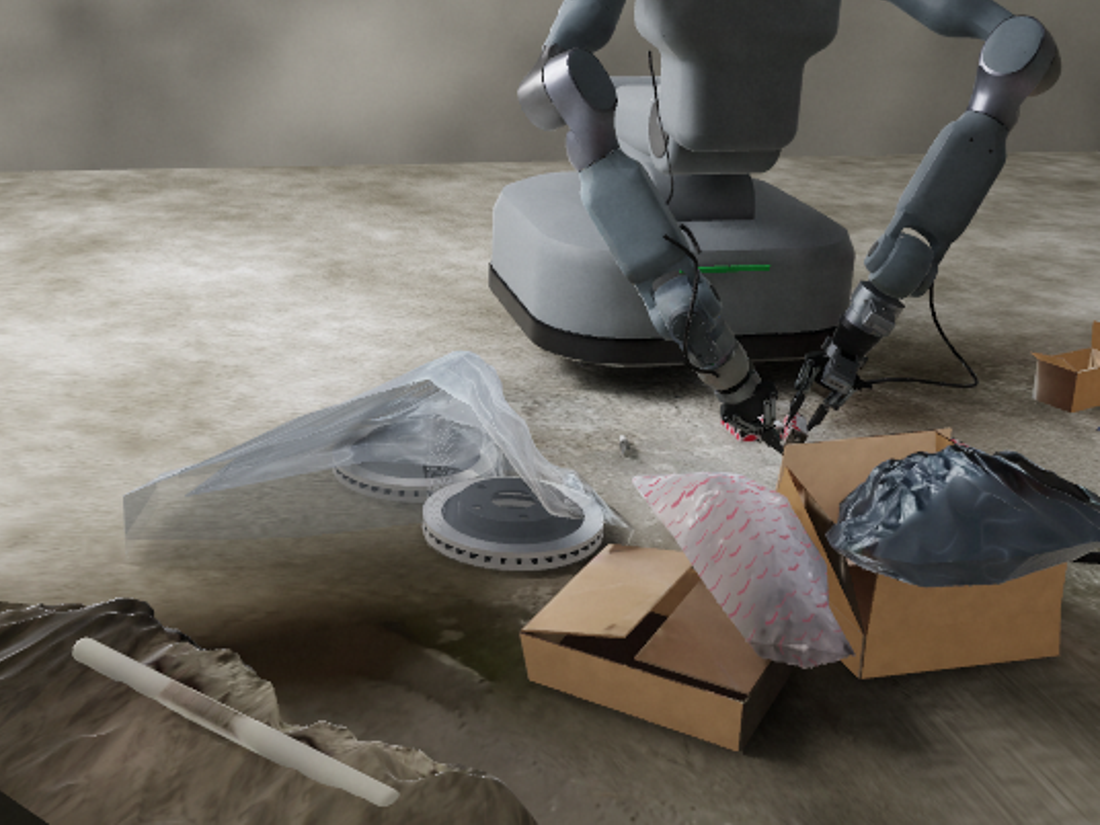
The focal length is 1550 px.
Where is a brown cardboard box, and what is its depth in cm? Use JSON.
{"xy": [635, 663], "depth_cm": 178.5}
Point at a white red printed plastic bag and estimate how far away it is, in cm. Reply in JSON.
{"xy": [739, 544], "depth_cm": 180.5}
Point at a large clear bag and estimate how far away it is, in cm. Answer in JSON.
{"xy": [468, 464], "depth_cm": 201.5}
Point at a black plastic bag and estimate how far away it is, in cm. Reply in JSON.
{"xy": [963, 499], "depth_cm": 172.1}
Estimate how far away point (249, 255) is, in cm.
343.4
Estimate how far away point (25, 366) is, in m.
2.709
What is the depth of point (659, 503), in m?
1.903
